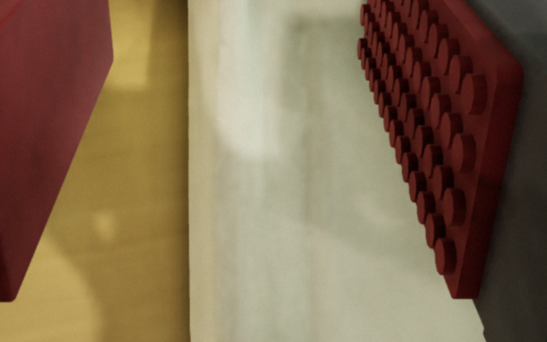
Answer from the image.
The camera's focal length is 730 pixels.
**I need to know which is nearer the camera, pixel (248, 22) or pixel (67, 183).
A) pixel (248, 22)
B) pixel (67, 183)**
A

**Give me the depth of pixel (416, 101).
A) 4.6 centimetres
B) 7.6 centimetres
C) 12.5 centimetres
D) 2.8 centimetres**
B

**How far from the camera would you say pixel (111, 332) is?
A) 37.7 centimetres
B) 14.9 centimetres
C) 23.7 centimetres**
B

